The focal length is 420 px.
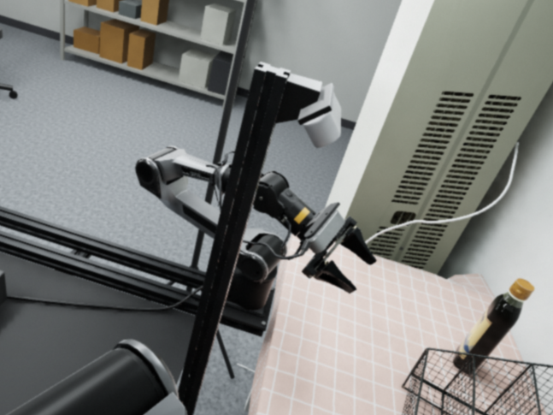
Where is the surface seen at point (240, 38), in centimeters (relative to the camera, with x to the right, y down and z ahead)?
(-9.6, -45.1, 110.1)

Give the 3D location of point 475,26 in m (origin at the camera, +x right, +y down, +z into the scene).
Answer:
(0.457, -0.415, 0.976)

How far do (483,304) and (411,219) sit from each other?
11.47 inches

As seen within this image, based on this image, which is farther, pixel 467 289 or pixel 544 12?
pixel 467 289

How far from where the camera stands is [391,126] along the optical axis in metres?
1.12

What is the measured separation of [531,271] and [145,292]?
917 millimetres

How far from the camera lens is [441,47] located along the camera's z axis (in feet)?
3.31

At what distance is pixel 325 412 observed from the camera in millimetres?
750

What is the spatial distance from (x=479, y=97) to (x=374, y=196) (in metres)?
0.37

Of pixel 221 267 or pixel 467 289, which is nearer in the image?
pixel 221 267

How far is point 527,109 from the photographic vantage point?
105.2cm

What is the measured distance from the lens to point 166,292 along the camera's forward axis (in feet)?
2.86

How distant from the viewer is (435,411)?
0.82m

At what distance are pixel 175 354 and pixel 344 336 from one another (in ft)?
1.16

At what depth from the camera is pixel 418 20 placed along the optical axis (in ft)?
3.50

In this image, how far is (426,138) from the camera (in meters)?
1.12

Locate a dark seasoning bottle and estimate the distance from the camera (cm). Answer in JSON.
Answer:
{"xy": [490, 330], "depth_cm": 85.2}

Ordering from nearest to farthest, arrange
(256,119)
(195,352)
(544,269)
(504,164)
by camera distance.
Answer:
(256,119), (195,352), (544,269), (504,164)
